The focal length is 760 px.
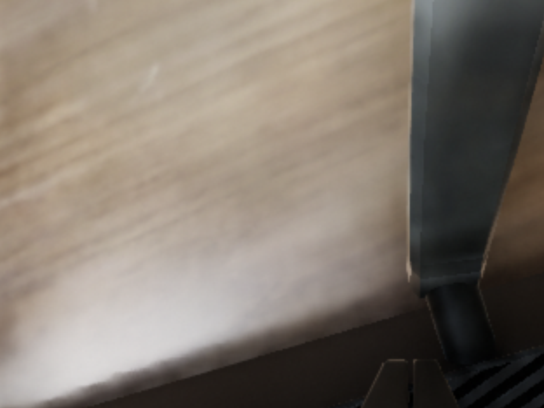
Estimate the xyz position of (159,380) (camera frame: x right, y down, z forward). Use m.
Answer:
(-0.026, 0.043, 0.198)

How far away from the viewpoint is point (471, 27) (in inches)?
3.17

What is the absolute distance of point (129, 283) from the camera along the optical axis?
19.5 centimetres

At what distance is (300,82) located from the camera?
0.178 meters

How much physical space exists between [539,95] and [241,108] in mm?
69

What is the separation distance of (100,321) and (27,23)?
0.073m

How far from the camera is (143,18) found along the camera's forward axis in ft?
0.602

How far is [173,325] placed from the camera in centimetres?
19.5

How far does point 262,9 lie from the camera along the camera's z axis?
0.177m

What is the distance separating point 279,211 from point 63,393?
7.1cm

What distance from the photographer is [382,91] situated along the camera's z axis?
0.571 ft

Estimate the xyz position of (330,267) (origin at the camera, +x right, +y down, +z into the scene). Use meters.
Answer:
(0.014, 0.015, 0.184)

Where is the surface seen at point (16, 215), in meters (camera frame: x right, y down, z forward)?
(-0.059, 0.002, 0.198)

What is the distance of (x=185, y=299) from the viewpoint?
0.632ft

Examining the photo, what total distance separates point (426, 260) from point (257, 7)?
0.248 ft

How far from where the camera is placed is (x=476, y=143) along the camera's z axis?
0.103 m
